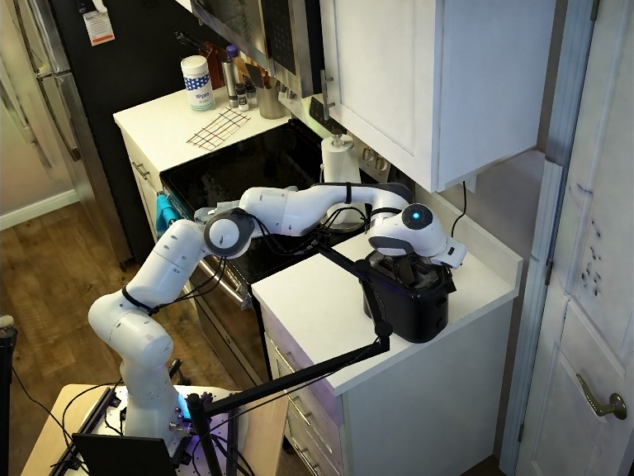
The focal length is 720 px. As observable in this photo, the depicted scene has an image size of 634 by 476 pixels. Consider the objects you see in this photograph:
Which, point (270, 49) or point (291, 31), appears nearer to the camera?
point (291, 31)

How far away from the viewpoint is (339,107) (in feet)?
6.420

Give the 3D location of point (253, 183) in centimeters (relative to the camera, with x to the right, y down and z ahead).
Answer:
(-23.1, -19.8, 264.1)

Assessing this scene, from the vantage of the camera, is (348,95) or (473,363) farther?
(473,363)

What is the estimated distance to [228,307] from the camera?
265.3 cm

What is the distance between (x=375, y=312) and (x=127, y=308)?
1.922 ft

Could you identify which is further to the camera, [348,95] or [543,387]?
[543,387]

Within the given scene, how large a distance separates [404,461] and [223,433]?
29.22 inches

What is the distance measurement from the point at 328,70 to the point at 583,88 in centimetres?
65.1

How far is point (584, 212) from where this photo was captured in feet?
5.712

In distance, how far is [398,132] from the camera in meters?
1.752

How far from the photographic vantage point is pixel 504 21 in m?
1.543

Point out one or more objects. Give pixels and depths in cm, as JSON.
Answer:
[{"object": "drawer", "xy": [307, 415], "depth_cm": 228.2}, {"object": "cabinet door", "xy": [364, 89], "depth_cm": 181.2}]

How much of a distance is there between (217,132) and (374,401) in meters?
1.352

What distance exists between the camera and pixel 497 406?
100.15 inches

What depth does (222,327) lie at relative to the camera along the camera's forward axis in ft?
9.452

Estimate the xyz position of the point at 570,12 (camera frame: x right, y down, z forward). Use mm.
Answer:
(544, -482, 1547)

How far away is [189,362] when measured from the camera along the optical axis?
10.539ft
